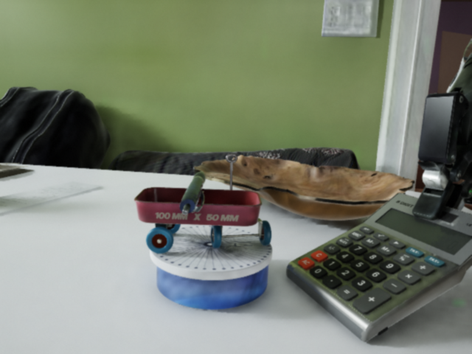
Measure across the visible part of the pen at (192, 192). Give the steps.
Physical size ≈ 1.6 cm
Endpoints: (186, 189), (204, 198)
Size in the image = √((204 - 186)² + (198 - 189)²) = 20 px
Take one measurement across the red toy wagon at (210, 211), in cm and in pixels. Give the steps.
Physical size ≈ 10.0 cm
Endpoints: (147, 234), (259, 195)
Size in the image = √((259 - 147)² + (234 - 195)²) = 119 px
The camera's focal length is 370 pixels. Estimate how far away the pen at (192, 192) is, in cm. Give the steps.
Depth = focal length × physical size / size in the image = 370 × 1.6 / 20 = 29.6 cm
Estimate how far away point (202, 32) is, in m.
1.281
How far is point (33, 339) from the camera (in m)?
0.229
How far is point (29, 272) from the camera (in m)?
0.316
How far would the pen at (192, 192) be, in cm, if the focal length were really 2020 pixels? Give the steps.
Depth = focal length × physical size / size in the image = 2020 × 1.6 / 20 = 161.6 cm
